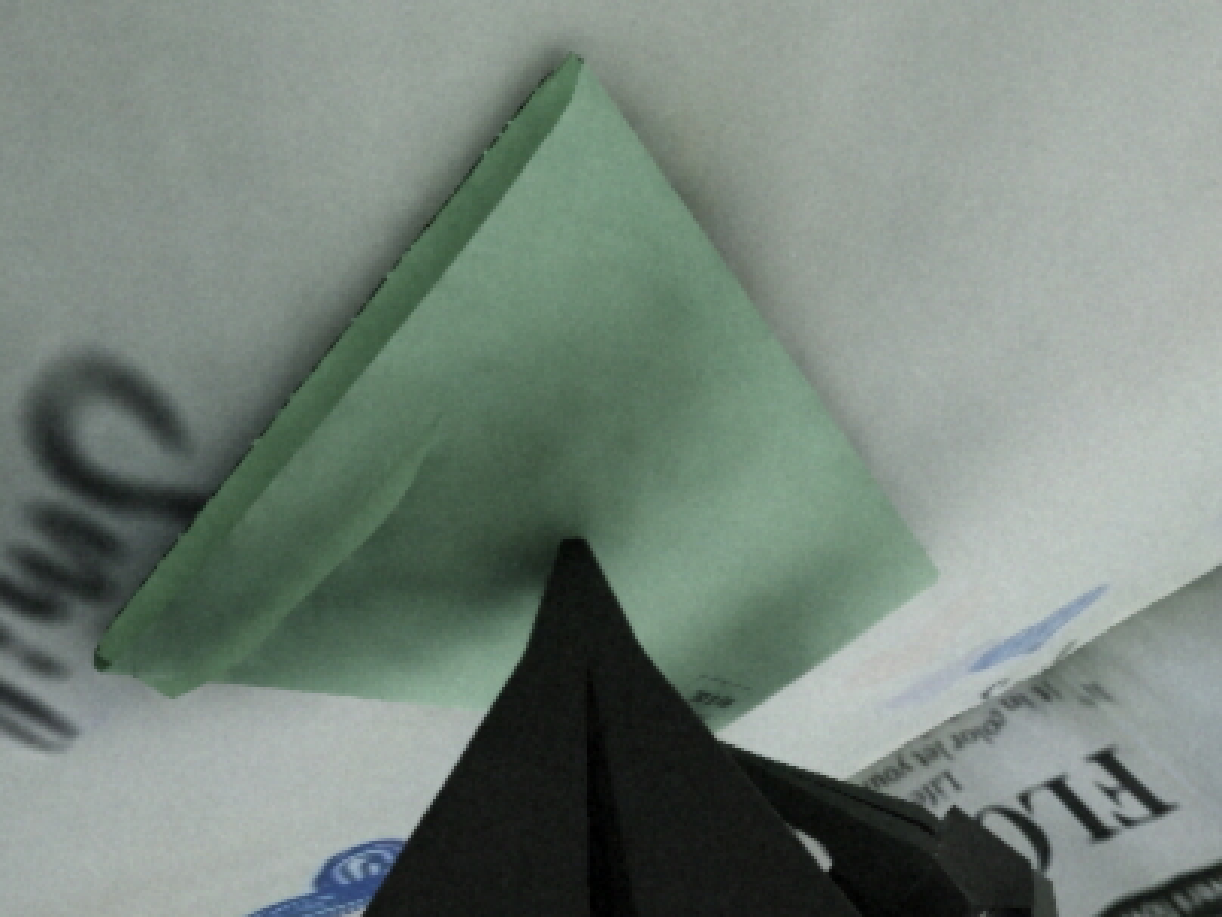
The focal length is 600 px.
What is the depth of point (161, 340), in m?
0.070
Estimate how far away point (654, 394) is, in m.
0.093
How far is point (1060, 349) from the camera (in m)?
0.144
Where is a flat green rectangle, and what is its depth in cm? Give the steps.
Position in the image: (467, 485)
Edges: (228, 683), (759, 314)
Apparent span = √((759 - 228)² + (683 - 314)²) = 647 px
Actual span ≈ 10.6 cm
Distance = focal length × actual span / apparent span = 600 × 10.6 / 647 = 9.8 cm
